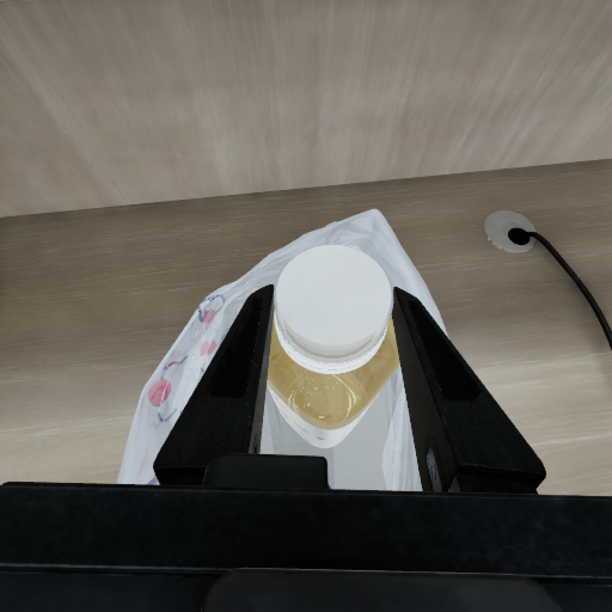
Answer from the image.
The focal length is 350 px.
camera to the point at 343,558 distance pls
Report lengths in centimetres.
4.5 cm

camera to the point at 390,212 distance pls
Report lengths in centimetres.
37.2 cm

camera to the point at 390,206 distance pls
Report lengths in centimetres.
37.5 cm

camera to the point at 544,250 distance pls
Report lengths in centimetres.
35.2 cm

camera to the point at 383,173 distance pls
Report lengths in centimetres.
38.1 cm

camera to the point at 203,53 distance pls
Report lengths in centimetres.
25.2 cm

